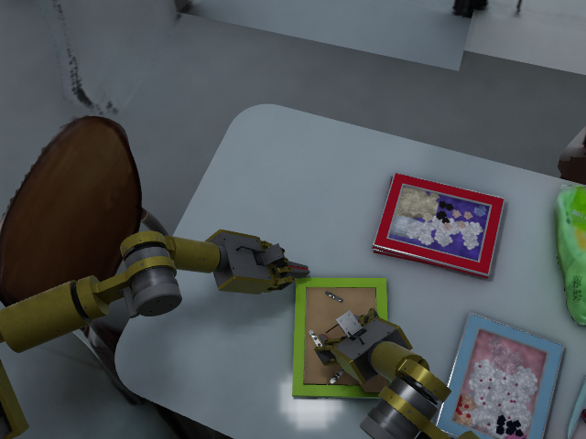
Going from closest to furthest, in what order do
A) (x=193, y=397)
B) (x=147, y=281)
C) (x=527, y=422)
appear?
(x=147, y=281), (x=527, y=422), (x=193, y=397)

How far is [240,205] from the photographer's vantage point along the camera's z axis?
129.8cm

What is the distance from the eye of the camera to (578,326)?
3.733 feet

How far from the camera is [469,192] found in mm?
1240

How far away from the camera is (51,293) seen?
2.832 feet

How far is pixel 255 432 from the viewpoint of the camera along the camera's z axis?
1.096m

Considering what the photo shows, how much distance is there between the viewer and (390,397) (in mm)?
752

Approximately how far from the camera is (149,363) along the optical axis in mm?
1163

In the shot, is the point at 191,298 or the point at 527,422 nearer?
the point at 527,422

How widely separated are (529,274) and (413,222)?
0.766 ft

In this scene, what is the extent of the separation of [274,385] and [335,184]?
16.64 inches

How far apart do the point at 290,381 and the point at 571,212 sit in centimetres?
61.1

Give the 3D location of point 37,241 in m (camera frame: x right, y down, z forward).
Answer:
(-0.497, 0.044, 1.241)

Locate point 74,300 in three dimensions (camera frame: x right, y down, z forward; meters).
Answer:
(-0.296, 0.110, 0.866)

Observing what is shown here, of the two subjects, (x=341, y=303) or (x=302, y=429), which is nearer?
(x=302, y=429)

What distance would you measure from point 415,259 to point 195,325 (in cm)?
42.9

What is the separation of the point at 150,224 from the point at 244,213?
1.184 ft

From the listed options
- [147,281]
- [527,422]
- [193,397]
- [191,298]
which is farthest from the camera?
[191,298]

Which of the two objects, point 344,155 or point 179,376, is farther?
point 344,155

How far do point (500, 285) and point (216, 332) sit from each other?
532 millimetres

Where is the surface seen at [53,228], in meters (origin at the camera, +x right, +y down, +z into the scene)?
(-0.481, 0.017, 1.285)

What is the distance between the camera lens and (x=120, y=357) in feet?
3.847

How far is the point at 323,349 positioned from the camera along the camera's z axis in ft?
3.381
